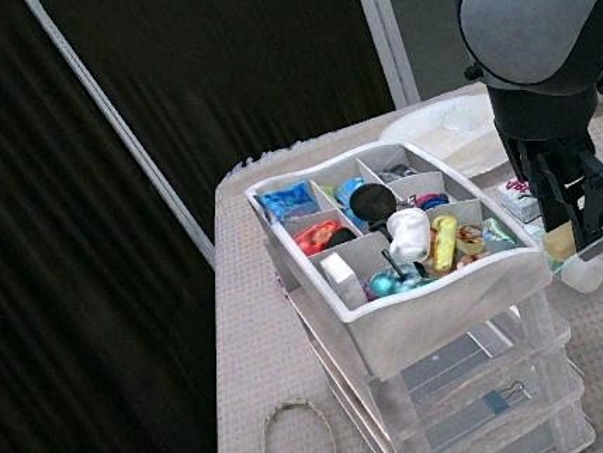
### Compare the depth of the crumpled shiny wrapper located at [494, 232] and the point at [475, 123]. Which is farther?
the point at [475, 123]

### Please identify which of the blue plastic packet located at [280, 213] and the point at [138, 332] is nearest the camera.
the blue plastic packet located at [280, 213]

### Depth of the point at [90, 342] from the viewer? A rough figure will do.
~1.3 meters

